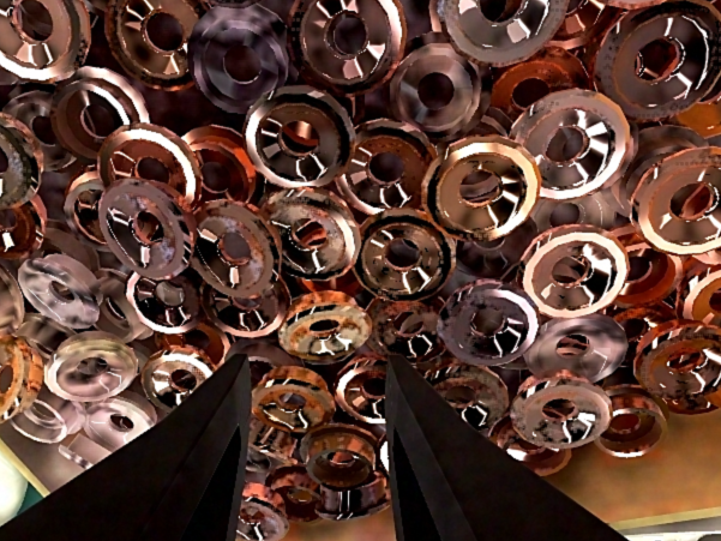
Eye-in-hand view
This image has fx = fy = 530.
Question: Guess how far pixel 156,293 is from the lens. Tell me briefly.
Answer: Roughly 0.128 metres from the viewpoint.

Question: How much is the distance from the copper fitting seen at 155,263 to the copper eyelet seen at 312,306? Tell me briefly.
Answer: About 0.033 metres, straight-line.

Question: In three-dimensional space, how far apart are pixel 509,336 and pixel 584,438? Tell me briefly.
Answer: Close to 0.031 metres.

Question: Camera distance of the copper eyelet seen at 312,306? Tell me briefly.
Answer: It's 0.112 metres away.

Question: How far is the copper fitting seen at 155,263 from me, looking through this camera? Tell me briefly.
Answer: Close to 0.103 metres.

